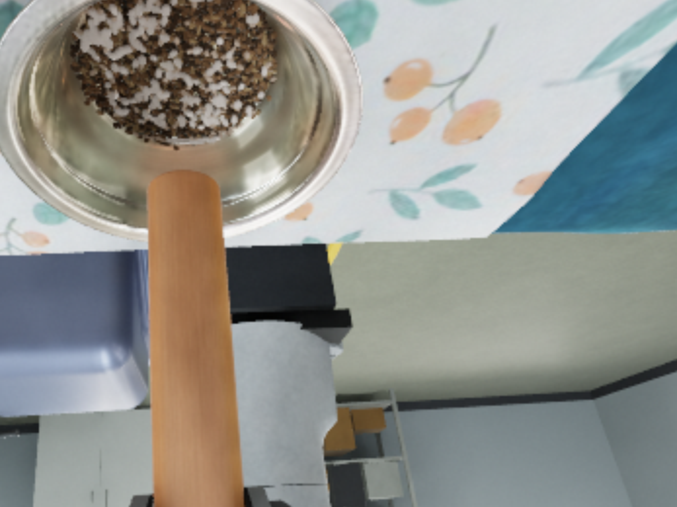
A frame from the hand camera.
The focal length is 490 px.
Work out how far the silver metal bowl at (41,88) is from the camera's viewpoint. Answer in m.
The depth is 0.166 meters.
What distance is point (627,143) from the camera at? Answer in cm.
Estimated at 32.9 centimeters.
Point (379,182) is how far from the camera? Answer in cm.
30.6 centimeters.
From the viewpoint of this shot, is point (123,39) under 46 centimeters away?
yep
